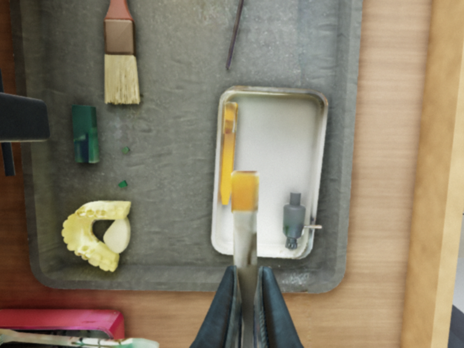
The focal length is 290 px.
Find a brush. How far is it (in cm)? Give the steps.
Location: (121, 83)
Edges: (105, 52), (136, 51)
Size in pixels = sqrt((136 - 105)^2 + (52 - 51)^2) = 31 px
Physical size ≈ 2.6 cm
Depth = focal length * physical size / size in pixels = 290 * 2.6 / 31 = 24.3 cm
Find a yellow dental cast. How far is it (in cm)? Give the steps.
Location: (107, 256)
Edges: (95, 266), (96, 201)
Size in pixels = sqrt((96 - 95)^2 + (266 - 201)^2) = 65 px
Physical size ≈ 5.8 cm
Depth = focal length * physical size / size in pixels = 290 * 5.8 / 65 = 25.9 cm
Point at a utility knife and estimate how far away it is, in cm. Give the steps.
Location: (229, 137)
Edges: (225, 204), (231, 102)
Size in pixels = sqrt((231 - 225)^2 + (204 - 102)^2) = 102 px
Physical size ≈ 9.1 cm
Depth = focal length * physical size / size in pixels = 290 * 9.1 / 102 = 25.9 cm
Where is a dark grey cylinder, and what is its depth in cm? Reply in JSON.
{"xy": [293, 219], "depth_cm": 25.5}
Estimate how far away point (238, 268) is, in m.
0.104
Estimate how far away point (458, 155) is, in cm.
23.2
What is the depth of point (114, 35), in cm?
24.6
